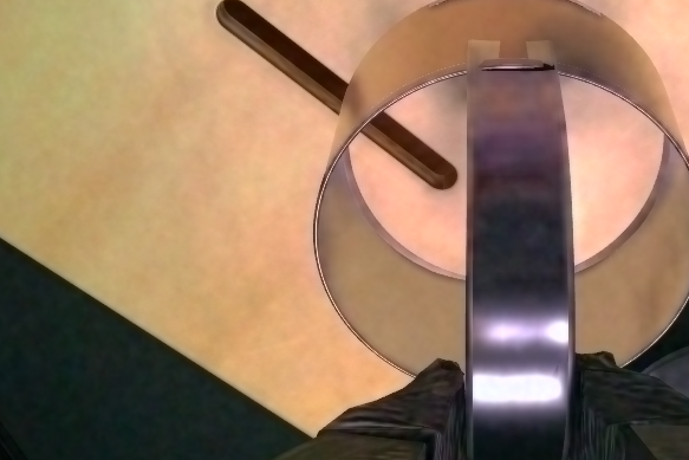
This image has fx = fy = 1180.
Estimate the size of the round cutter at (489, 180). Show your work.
Actual span ≈ 6.3 cm
Opposite edges: (379, 38), (630, 362)
Span in pixels = √((630 − 379)² + (362 − 38)²) = 410 px
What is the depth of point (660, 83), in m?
0.184
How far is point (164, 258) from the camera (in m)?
0.258
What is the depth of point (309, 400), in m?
0.278
